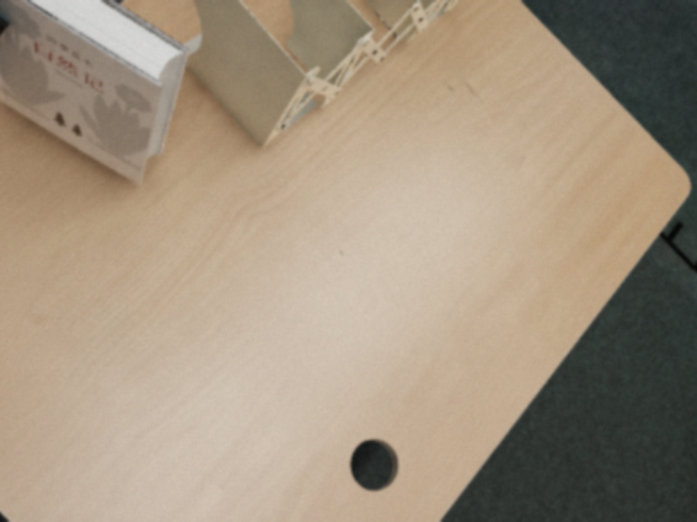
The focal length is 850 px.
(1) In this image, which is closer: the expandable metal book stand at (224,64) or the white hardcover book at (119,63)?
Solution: The white hardcover book.
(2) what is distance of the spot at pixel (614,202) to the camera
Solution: Roughly 1.010 meters.
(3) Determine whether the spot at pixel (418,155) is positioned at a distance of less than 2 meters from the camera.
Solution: Yep.
